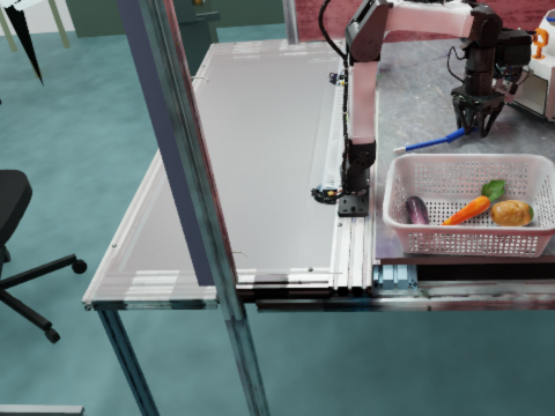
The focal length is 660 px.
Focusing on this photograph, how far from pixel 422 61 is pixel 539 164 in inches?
30.74

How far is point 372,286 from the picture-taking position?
1.39 meters

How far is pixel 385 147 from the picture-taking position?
1.71m

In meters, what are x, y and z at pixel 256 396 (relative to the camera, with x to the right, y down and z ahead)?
(-0.050, 0.448, 1.559)

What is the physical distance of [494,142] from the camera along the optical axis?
5.449ft

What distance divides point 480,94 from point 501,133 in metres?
0.34

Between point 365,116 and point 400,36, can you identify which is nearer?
point 365,116

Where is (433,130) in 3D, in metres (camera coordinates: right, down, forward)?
(0.418, -0.210, 1.748)

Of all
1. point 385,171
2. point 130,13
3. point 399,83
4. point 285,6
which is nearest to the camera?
point 130,13

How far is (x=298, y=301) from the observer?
1377 mm

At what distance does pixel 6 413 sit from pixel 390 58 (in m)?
1.54

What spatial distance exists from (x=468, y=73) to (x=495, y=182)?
9.81 inches

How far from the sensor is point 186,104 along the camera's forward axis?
1094mm

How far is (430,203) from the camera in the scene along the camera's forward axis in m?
1.50

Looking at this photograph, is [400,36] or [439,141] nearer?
[439,141]

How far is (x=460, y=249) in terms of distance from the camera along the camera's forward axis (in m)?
1.31

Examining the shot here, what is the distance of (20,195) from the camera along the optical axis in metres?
2.30

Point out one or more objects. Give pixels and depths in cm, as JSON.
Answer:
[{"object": "brown potato", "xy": [515, 215], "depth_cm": 134.8}, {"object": "white plastic basket", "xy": [539, 169], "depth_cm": 140.5}, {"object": "eggplant", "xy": [417, 205], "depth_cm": 142.9}, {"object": "orange carrot", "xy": [485, 201], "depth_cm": 142.3}]
